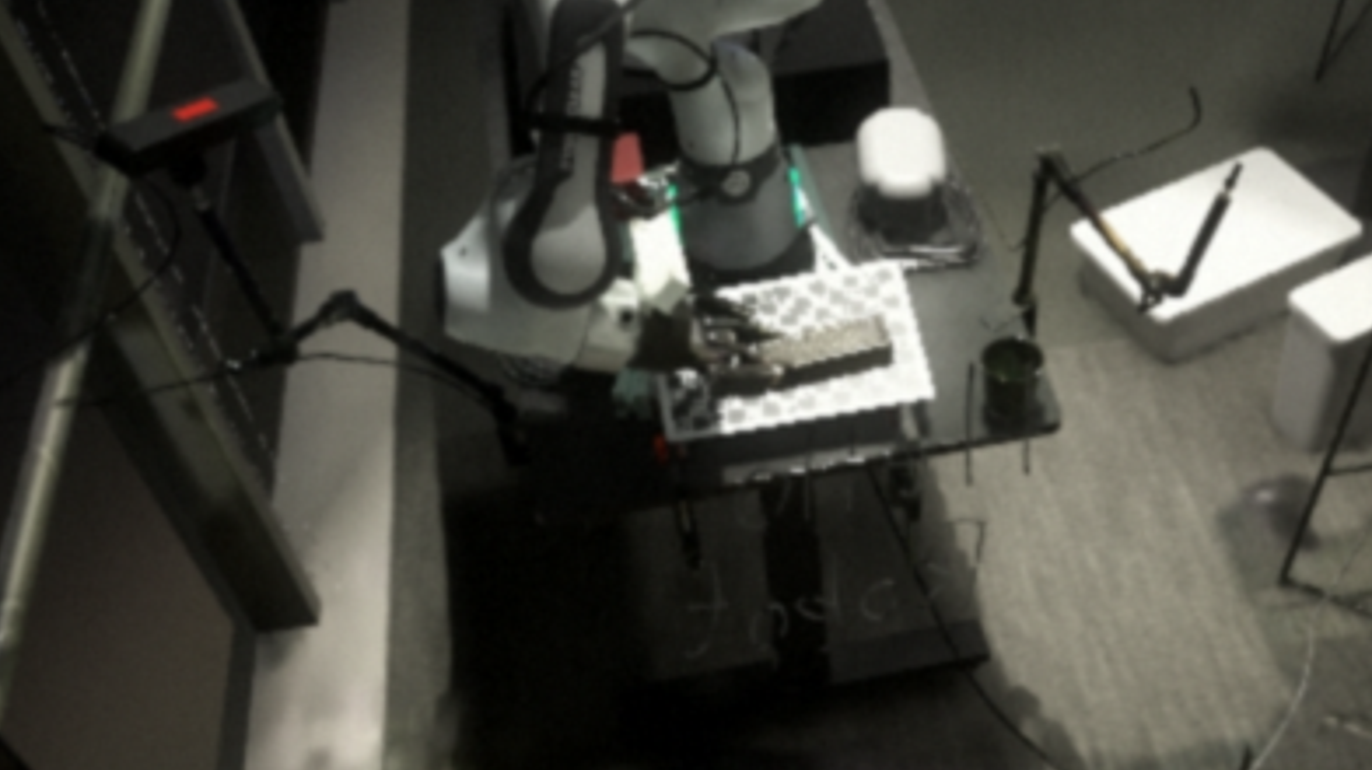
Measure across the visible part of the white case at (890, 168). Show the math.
Real size ≈ 10.8 cm
Edge pixels: (857, 168), (945, 168)
Size in pixels = 945 − 857 = 88 px
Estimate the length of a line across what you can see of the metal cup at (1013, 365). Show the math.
Real size ≈ 9.4 cm
Edge pixels: (1013, 336), (1013, 419)
Size in pixels = 419 − 336 = 83 px
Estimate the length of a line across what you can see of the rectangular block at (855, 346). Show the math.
Real size ≈ 10.2 cm
Edge pixels: (791, 361), (891, 338)
Size in pixels = √((891 − 791)² + (361 − 338)²) = 103 px
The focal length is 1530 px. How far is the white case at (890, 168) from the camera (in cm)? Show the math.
Depth = focal length × real size ÷ size in pixels = 1530 × 10.8 ÷ 88 = 187.8 cm
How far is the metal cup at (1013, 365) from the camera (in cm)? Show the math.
Depth = focal length × real size ÷ size in pixels = 1530 × 9.4 ÷ 83 = 173.3 cm
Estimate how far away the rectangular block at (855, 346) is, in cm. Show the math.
Depth = focal length × real size ÷ size in pixels = 1530 × 10.2 ÷ 103 = 151.5 cm
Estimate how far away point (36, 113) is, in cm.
176.6
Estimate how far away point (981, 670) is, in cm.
243.6
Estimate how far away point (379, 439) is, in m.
2.810
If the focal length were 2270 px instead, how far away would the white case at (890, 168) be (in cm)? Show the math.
Depth = focal length × real size ÷ size in pixels = 2270 × 10.8 ÷ 88 = 278.6 cm
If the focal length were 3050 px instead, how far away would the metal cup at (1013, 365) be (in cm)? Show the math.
Depth = focal length × real size ÷ size in pixels = 3050 × 9.4 ÷ 83 = 345.4 cm
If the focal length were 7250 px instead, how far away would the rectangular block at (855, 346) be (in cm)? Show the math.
Depth = focal length × real size ÷ size in pixels = 7250 × 10.2 ÷ 103 = 718.0 cm
